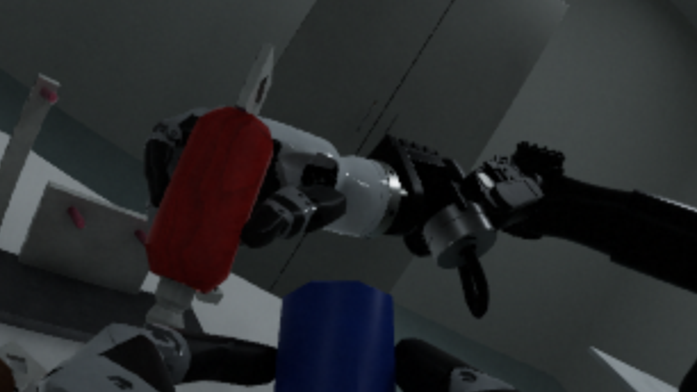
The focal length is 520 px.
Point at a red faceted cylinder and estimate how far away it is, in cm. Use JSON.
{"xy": [185, 231], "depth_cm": 19.1}
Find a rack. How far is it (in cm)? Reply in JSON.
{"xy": [80, 242], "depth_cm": 42.8}
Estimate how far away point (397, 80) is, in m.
2.001
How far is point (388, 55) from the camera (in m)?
1.980
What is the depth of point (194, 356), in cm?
9.6
